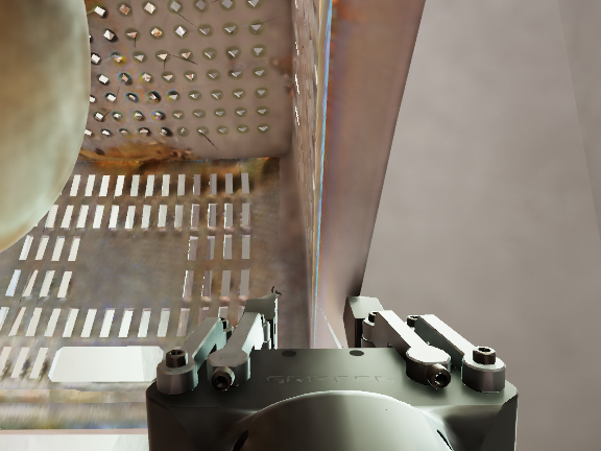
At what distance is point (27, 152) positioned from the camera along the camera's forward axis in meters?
0.20

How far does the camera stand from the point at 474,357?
0.12 meters

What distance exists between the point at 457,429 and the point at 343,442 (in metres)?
0.04

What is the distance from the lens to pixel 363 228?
0.16 m

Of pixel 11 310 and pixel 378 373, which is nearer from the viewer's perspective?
pixel 378 373

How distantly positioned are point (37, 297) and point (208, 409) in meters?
0.37

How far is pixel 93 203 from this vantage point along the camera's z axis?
0.47m

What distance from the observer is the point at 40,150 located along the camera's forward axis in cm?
21.0

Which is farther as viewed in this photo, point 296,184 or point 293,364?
point 296,184

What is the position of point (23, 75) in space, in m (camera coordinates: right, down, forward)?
(-0.108, -0.058, 0.175)

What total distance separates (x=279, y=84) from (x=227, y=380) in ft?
1.18

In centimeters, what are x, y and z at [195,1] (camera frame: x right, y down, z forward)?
(-8.3, -17.7, 36.3)

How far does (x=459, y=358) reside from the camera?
12.5 centimetres

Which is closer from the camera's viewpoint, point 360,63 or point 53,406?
point 360,63

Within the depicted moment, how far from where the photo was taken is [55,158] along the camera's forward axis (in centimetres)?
23.0

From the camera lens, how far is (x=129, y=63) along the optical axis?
1.319 feet

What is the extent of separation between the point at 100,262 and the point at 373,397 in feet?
1.30
